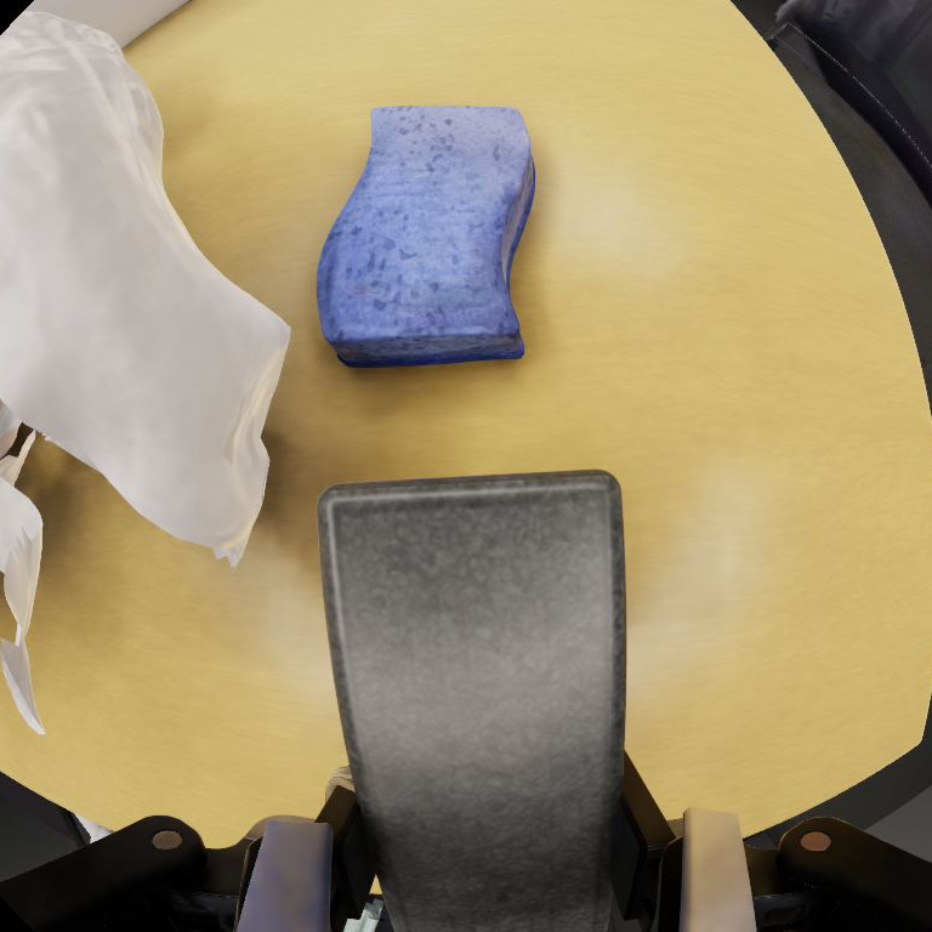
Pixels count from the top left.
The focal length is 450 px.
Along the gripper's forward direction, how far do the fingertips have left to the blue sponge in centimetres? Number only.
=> 3.0
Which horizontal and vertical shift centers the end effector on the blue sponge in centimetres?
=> left 3.0 and up 14.9
